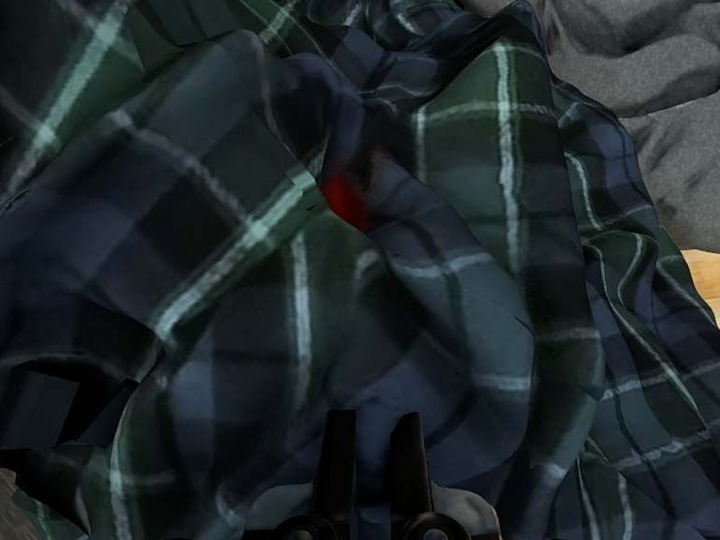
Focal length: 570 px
The point at (307, 309) lies at roughly 0.147 m from the camera.
Measured from the camera, the farther of the point at (560, 237) and the point at (182, 130) is the point at (560, 237).
Of the point at (233, 211) and the point at (530, 21), the more remote from the camera is the point at (530, 21).
Comparing how far the point at (219, 351) and the point at (43, 499) are from the camera, the nearer is the point at (219, 351).
Taking depth into account, the point at (219, 351) and the point at (233, 211) are 0.035 m apart.
